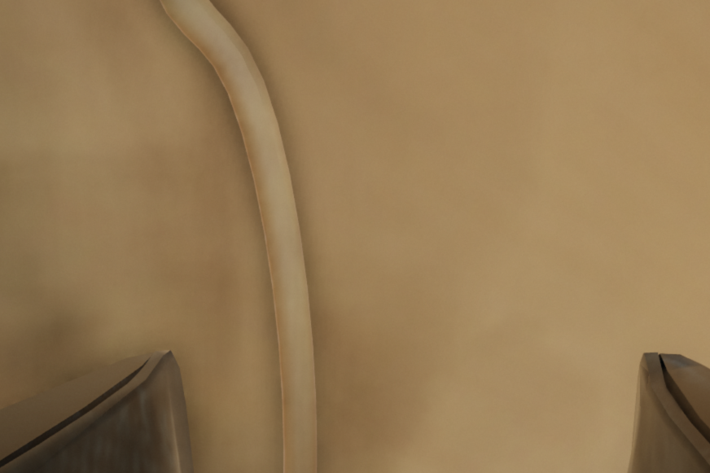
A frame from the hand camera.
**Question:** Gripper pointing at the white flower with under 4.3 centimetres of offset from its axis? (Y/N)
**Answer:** Y

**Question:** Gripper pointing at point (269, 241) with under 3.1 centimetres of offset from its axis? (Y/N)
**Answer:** Y

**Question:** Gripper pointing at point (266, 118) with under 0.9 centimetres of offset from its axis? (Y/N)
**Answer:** N

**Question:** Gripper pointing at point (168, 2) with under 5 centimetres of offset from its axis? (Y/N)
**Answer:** Y

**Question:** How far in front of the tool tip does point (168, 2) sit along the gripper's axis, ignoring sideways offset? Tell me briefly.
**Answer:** Approx. 1.5 centimetres.

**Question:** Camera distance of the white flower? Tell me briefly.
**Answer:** Roughly 8.5 centimetres.

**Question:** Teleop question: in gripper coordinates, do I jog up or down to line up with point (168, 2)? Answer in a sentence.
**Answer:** Shift up.

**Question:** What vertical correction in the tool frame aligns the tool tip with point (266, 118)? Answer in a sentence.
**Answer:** Shift 1.8 centimetres up.

